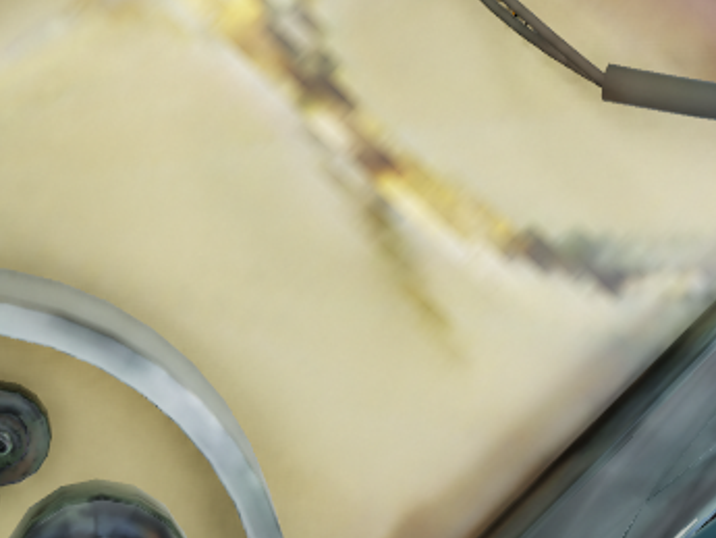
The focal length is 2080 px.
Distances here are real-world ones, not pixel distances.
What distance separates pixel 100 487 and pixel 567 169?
0.436 feet

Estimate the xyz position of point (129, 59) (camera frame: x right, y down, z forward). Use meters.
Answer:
(-0.027, -0.025, 0.248)

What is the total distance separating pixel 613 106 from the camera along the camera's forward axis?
25.7cm

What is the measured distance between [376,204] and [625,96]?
0.106ft

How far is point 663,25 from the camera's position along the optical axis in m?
0.26

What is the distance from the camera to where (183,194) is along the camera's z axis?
0.25 metres

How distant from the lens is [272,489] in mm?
262

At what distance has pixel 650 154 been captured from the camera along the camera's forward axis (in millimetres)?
259

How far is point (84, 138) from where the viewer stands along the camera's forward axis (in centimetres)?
24.9

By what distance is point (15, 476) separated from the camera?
25.2 centimetres

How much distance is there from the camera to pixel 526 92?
0.26m

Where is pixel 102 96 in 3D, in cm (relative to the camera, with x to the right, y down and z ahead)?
(-3.0, -2.1, 24.8)

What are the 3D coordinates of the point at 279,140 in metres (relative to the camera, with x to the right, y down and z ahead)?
(-0.010, -0.016, 0.252)

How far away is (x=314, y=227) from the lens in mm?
255
